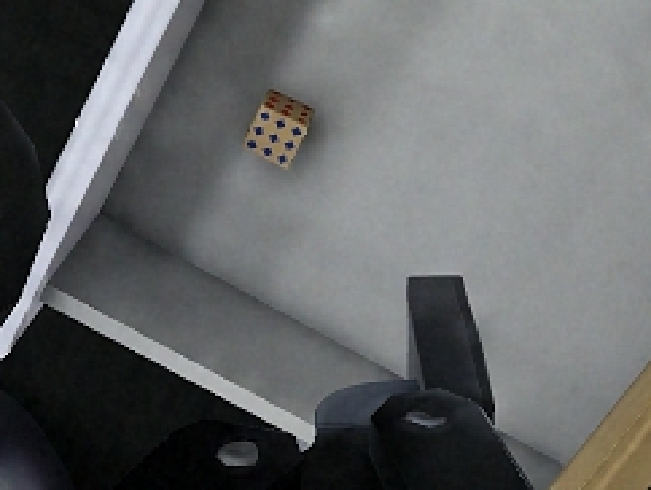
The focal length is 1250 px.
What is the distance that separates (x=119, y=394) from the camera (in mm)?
1686

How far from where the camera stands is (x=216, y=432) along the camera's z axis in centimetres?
12.2

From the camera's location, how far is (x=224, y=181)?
0.740m

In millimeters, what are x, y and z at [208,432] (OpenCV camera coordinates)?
(-11, 18, 122)

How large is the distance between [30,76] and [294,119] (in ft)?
2.904

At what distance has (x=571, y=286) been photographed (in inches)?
29.01

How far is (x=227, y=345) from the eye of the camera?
719 mm

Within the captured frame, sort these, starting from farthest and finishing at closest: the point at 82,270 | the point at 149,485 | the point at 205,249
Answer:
the point at 205,249
the point at 82,270
the point at 149,485

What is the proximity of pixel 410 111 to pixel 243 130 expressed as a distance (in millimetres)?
98

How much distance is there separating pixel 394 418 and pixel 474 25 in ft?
1.878

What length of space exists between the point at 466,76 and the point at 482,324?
0.519ft

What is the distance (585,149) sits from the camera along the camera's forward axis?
69.6cm

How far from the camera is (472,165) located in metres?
0.711

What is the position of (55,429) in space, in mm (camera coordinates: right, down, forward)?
(-369, 251, 1729)

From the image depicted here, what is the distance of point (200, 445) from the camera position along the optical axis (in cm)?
12.0

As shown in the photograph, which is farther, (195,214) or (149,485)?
(195,214)

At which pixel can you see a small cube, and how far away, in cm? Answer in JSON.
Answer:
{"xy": [286, 114], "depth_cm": 68.6}
